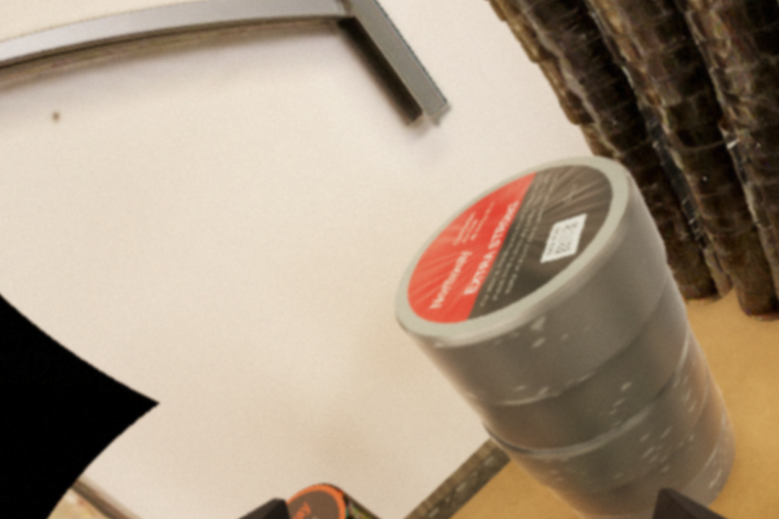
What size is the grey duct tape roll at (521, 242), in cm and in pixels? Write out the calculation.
Actual size ≈ 13.1 cm
Edges: (425, 356), (647, 208)
Apparent size = sqrt((647 - 425)^2 + (356 - 208)^2) = 267 px
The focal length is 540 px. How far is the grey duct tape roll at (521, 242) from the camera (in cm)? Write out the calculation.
Depth = focal length * actual size / apparent size = 540 * 13.1 / 267 = 26.5 cm
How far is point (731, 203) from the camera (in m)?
0.372
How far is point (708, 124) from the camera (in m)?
0.338
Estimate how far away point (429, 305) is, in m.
0.283
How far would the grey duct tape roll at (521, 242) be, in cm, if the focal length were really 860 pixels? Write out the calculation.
Depth = focal length * actual size / apparent size = 860 * 13.1 / 267 = 42.2 cm
